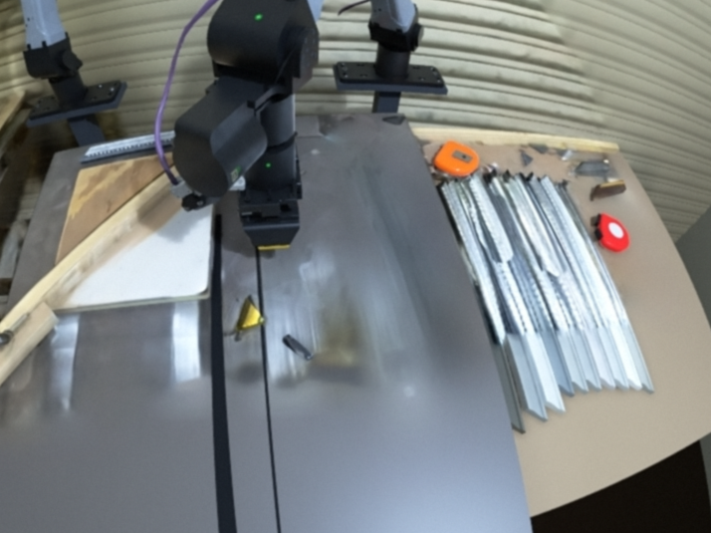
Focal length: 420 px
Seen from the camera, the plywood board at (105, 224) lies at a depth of 46.4 cm.
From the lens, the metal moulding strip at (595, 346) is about 51.2 cm away.
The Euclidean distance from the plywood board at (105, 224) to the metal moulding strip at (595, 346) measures 67.8 cm.
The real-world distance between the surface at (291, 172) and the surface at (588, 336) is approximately 44.4 cm.
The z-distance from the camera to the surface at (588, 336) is 51.6 cm.
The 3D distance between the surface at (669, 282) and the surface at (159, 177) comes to 85.8 cm.
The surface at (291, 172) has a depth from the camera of 41.6 cm.
